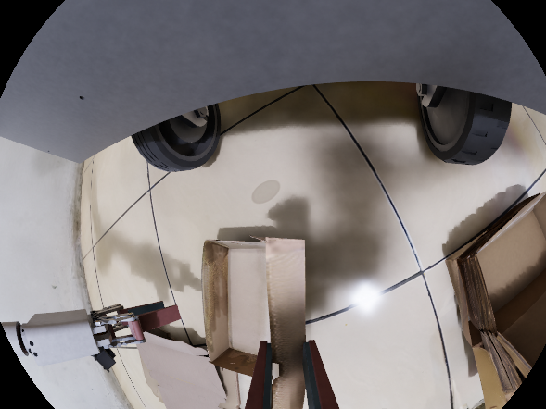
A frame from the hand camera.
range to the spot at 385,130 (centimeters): 25.7
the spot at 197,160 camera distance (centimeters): 29.1
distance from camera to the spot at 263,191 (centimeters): 30.8
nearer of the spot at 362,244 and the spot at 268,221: spot at 362,244
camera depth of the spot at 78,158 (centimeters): 17.4
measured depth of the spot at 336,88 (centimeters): 29.6
